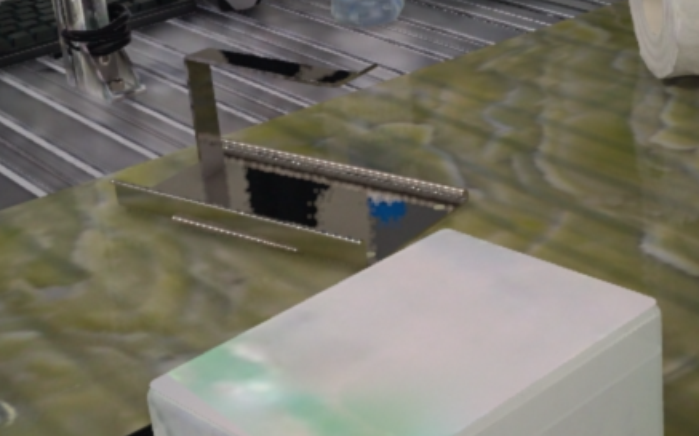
The spot at 319,174 from the silver metal holder at pixel 258,182, distance? Use a full sentence.

The segment joining the spot at 319,174 and the silver metal holder at pixel 258,182 has a length of 0.037 metres.

I want to know how far the spot at 34,123 is from the spot at 487,48. Use a full sentence.

The distance from the spot at 34,123 to the spot at 487,48 is 0.331 metres.

When you look at this photo, can you tell me which of the two, the spot at 115,353 or the silver metal holder at pixel 258,182, is positioned farther away from the camera that took it? Use a full sentence.

Comparing how far the spot at 115,353 and the silver metal holder at pixel 258,182 are from the camera, the farther is the silver metal holder at pixel 258,182.

Check which of the spot at 319,174 and the spot at 34,123 is farther from the camera. Use a full sentence.

Of the spot at 319,174 and the spot at 34,123, the camera is farther from the spot at 34,123.

